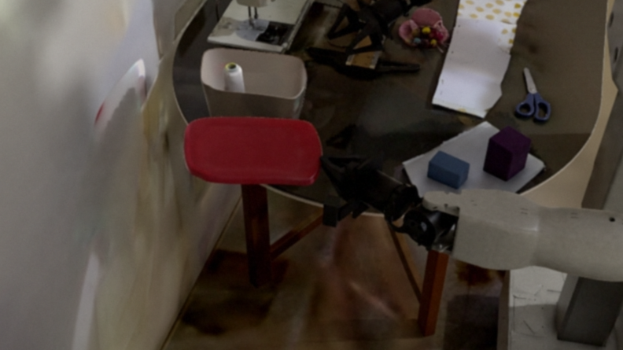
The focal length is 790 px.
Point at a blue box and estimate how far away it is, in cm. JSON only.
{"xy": [440, 164], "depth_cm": 151.5}
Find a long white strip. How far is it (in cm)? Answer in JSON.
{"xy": [473, 54], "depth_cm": 187.3}
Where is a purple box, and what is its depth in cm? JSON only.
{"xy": [508, 142], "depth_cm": 150.8}
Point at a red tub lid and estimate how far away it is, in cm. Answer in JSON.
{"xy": [243, 161], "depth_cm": 128.7}
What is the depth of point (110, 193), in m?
1.699
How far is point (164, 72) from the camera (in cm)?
184.4
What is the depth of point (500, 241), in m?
1.167
